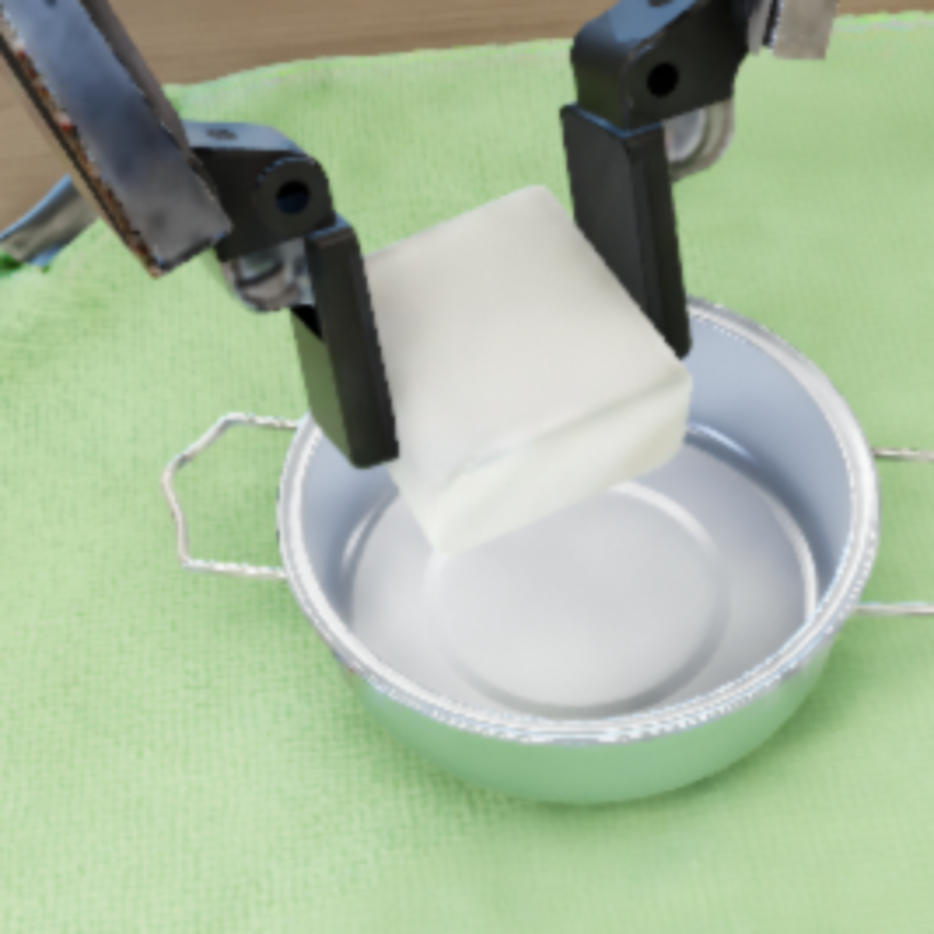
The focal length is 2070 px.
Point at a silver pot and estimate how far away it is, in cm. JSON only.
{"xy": [680, 680], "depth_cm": 35.2}
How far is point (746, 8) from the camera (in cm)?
29.0
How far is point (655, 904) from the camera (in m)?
0.328
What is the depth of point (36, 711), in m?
0.371
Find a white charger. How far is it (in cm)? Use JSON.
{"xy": [526, 320], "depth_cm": 30.8}
